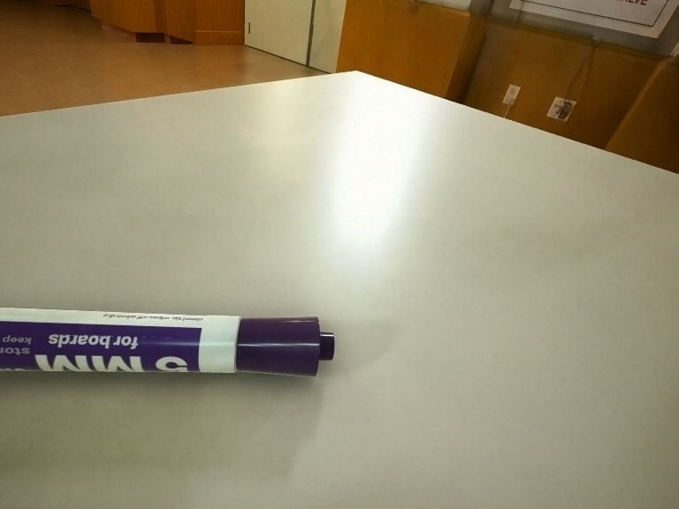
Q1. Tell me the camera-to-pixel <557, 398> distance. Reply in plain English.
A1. 12.7 cm.

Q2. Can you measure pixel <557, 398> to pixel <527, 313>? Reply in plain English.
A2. They're about 4.2 cm apart.

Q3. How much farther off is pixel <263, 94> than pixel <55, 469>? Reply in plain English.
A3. By about 27.0 cm.

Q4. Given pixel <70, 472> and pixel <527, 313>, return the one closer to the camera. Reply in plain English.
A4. Should be pixel <70, 472>.

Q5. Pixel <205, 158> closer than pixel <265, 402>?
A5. No.

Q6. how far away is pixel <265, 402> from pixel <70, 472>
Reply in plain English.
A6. Looks like 4.8 cm.

